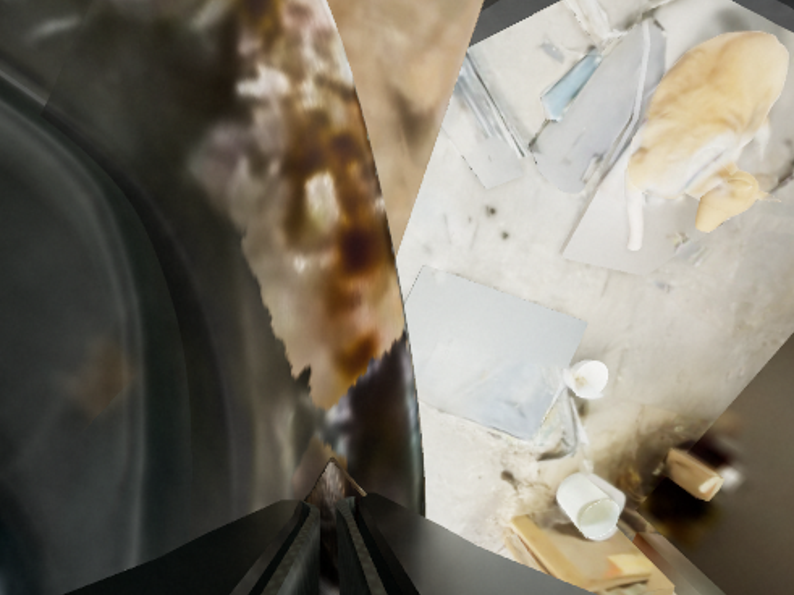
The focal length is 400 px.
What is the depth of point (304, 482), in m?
0.07
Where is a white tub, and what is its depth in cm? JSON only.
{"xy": [589, 518], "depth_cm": 136.0}
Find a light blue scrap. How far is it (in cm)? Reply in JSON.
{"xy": [566, 86], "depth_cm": 105.8}
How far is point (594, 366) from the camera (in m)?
1.27
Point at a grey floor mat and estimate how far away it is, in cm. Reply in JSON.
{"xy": [497, 382], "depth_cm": 123.4}
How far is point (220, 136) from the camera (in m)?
0.07
